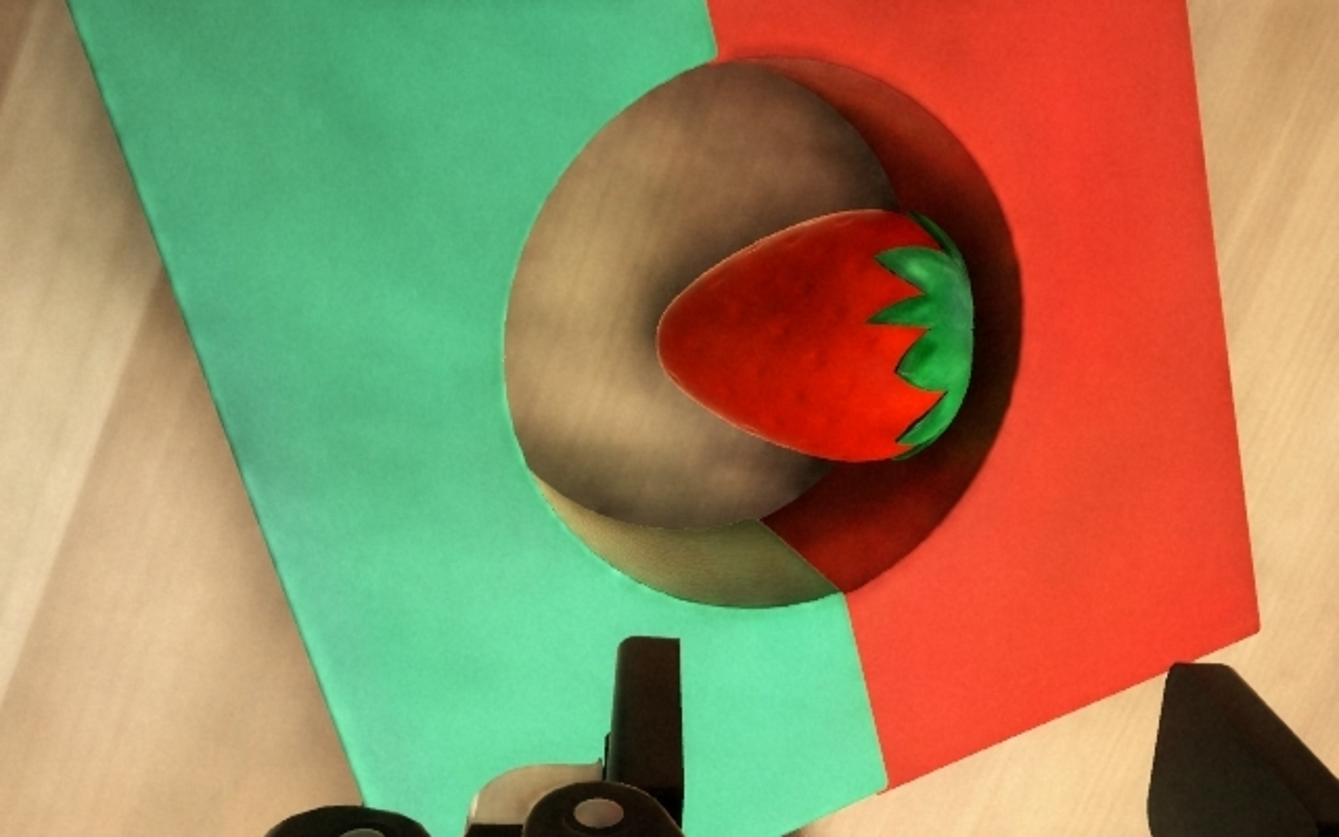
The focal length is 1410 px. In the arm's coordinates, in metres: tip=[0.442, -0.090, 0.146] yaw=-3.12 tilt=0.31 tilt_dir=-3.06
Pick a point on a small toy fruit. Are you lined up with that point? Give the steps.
Small toy fruit: at (789, 344)
Where the gripper would land: (689, 504)
Gap right in the picture: about 0.003 m
Gap up in the picture: about 0.034 m
Picture right, in the arm's axes = (cos(yaw), sin(yaw)) = (cos(-3.12), sin(-3.12)) = (-1.000, -0.022)
Picture up, in the arm's axes = (-sin(yaw), cos(yaw)) = (0.022, -1.000)
Move = gap right * picture right + gap up * picture up = 0.003 * (-1.000, -0.022) + 0.034 * (0.022, -1.000) = (-0.002, -0.034) m
Target = tip + move = (0.442, -0.090) + (-0.002, -0.034) = (0.440, -0.124) m
Distance to move = sqrt((-0.002)^2 + (-0.034)^2) = 0.034 m
Lined up (within 0.02 m)? 0.034 >= 0.02, so no
